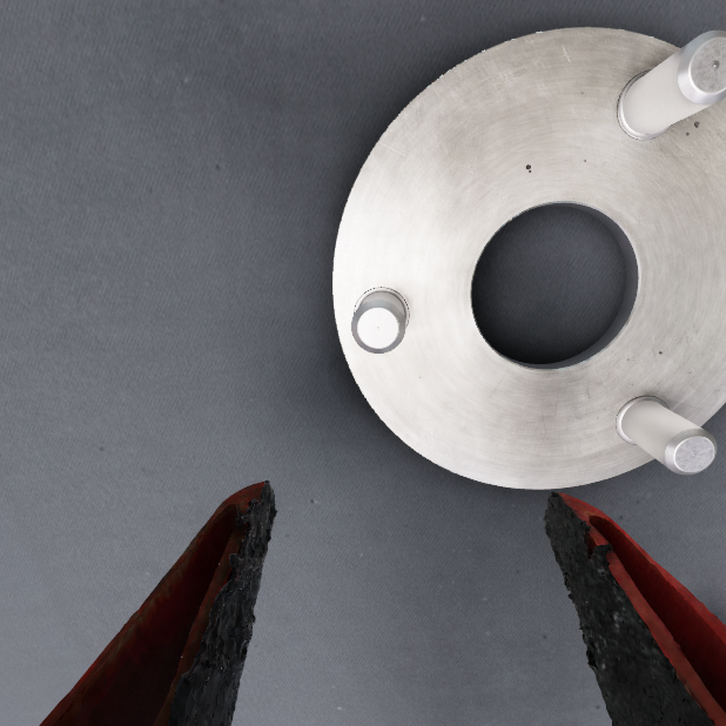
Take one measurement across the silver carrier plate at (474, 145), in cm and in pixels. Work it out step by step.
Physical span ≈ 13.7 cm
Opposite edges: (562, 28), (562, 488)
Span in the image = 488 - 28 = 460 px
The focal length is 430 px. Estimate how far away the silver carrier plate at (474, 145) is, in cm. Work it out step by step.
Distance from the camera = focal length · physical span / span in the image = 430 · 13.7 / 460 = 12.8 cm
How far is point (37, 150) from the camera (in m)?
0.13
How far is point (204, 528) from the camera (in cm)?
7.8
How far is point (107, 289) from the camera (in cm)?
14.5
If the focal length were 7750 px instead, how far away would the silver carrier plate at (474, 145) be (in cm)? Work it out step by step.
Distance from the camera = focal length · physical span / span in the image = 7750 · 13.7 / 460 = 230.8 cm
